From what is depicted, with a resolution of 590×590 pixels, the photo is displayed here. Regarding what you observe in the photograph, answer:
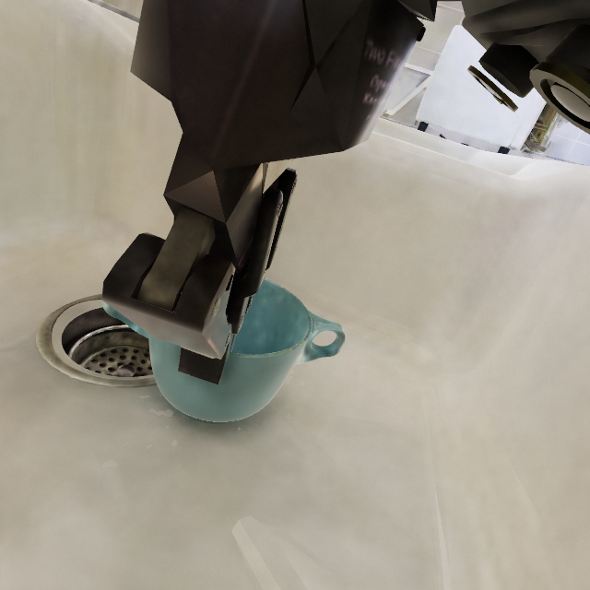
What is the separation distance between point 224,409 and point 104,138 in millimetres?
289

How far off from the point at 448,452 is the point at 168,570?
0.183 meters

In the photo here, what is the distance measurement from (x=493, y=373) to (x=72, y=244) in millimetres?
378

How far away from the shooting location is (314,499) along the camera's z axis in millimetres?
202

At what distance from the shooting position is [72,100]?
0.325m

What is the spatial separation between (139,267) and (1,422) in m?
0.161

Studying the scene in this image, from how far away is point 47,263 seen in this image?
0.320 meters

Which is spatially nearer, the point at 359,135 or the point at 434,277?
the point at 359,135

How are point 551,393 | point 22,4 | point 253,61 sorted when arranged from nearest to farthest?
1. point 253,61
2. point 551,393
3. point 22,4

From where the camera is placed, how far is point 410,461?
0.242 metres

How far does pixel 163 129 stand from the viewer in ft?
1.159

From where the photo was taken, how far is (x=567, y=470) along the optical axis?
18.1 centimetres

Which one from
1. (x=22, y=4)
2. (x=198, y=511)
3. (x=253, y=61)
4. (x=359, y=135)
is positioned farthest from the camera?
(x=22, y=4)

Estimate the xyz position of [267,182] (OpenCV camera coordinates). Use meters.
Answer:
(-0.008, -0.033, 0.109)

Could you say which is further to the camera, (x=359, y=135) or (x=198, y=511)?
(x=198, y=511)

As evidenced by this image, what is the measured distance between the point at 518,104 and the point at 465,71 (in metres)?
0.127

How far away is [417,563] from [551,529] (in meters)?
0.064

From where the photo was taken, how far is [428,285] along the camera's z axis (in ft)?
1.143

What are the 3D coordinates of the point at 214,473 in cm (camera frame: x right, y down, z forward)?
(-4.3, 9.4, 20.1)

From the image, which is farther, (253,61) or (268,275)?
(268,275)

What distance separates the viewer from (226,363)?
188 millimetres

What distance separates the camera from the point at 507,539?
19.0cm

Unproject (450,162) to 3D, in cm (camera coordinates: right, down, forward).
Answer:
(13.0, -11.1, 31.8)
